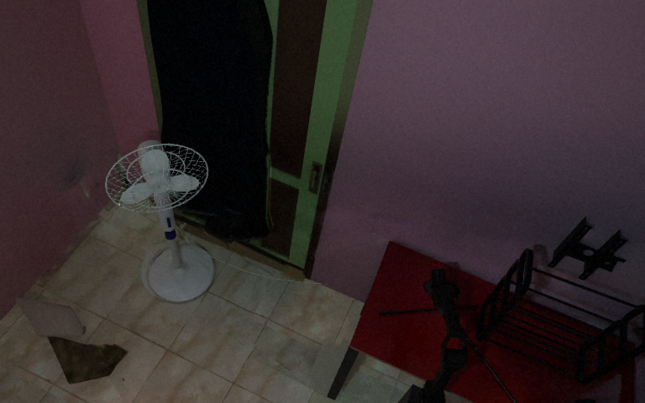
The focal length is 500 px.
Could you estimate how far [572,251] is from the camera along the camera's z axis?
6.715 feet

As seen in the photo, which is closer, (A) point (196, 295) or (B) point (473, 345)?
(B) point (473, 345)

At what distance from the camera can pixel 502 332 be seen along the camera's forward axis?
2186 millimetres

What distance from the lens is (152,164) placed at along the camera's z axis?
2059 mm

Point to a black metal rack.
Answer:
(601,348)

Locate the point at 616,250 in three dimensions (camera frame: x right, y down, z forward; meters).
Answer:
(1.119, 0.187, 1.914)

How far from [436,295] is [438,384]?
31.6 cm

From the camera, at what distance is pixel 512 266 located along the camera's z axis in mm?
1976

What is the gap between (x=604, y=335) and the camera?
2063mm

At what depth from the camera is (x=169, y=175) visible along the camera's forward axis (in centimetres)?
215.1

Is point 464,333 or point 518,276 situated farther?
point 464,333

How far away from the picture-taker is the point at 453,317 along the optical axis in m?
1.774

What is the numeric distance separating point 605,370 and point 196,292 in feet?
6.752

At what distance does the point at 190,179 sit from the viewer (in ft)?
7.269

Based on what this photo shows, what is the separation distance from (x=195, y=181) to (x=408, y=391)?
125.1cm

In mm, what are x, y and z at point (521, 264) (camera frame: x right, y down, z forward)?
(749, 239, 1900)

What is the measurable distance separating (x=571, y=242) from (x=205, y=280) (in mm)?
1954
